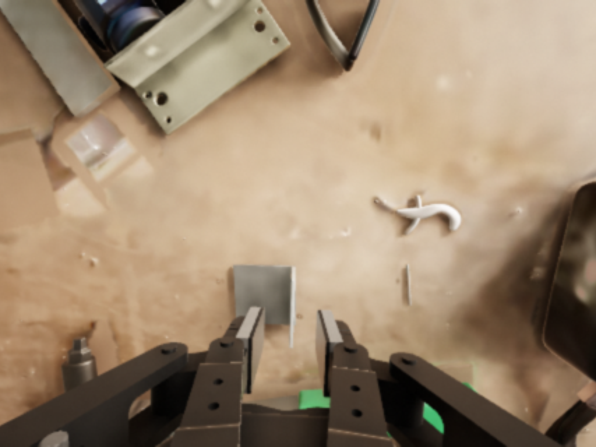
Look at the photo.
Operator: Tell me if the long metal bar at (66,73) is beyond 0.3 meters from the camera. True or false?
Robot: false
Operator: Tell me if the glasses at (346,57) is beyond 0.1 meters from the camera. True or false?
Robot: true
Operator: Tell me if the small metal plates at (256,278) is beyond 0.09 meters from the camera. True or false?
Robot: true
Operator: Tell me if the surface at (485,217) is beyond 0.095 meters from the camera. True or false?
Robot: true
